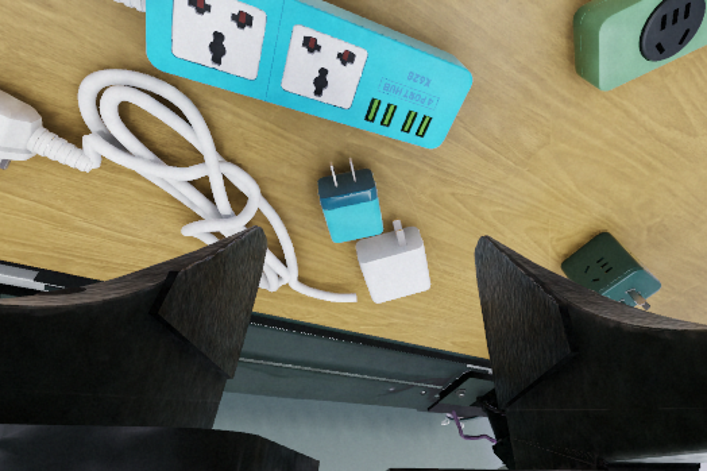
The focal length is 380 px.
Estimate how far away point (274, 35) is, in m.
0.174
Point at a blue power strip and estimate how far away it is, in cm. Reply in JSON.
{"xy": [374, 80], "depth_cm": 19.7}
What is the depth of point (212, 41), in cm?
17.3
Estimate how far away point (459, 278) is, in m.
0.372
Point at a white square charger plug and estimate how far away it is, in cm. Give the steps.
Location: (382, 269)
Edge pixels: (361, 271), (424, 249)
Apparent size = sqrt((424 - 361)**2 + (271 - 249)**2) = 67 px
True size ~ 5.3 cm
Depth = focal length * true size / apparent size = 380 * 5.3 / 67 = 30.1 cm
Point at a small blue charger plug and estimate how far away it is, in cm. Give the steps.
Location: (347, 196)
Edge pixels: (343, 172), (357, 238)
Apparent size = sqrt((357 - 343)**2 + (238 - 172)**2) = 67 px
True size ~ 4.7 cm
Depth = focal length * true size / apparent size = 380 * 4.7 / 67 = 26.7 cm
